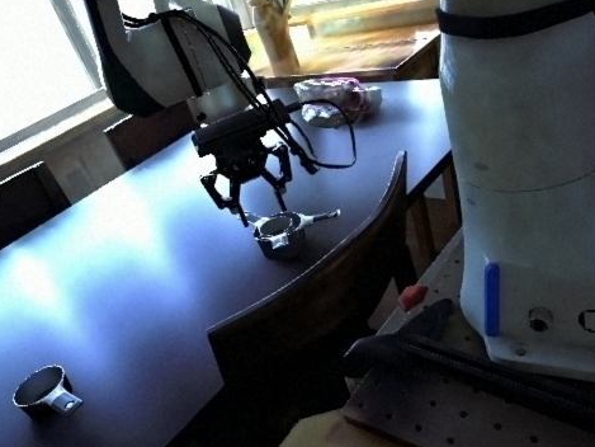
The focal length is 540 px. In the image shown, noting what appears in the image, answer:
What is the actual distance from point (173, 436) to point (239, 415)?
0.306 feet

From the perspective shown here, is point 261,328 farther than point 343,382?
No

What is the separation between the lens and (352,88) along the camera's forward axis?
127.3 centimetres

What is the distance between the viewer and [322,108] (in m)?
1.357

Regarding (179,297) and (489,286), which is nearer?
(489,286)

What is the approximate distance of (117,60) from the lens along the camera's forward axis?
1.974 ft

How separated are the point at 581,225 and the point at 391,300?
156.0 centimetres

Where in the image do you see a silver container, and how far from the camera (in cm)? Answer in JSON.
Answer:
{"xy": [298, 241], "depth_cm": 89.2}

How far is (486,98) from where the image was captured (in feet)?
1.154

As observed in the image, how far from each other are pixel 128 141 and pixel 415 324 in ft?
4.242

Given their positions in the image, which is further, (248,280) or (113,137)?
(113,137)

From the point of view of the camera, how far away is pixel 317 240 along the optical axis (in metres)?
0.920

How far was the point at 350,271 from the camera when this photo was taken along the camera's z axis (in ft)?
2.279

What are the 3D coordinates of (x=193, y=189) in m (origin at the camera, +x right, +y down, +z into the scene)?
(-0.248, -0.080, 1.281)

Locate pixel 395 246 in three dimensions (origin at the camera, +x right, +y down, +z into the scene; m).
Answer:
(0.153, 0.037, 0.840)

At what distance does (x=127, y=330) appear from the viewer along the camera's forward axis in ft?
2.819

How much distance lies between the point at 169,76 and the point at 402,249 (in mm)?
483

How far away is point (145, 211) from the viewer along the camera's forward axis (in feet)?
4.123
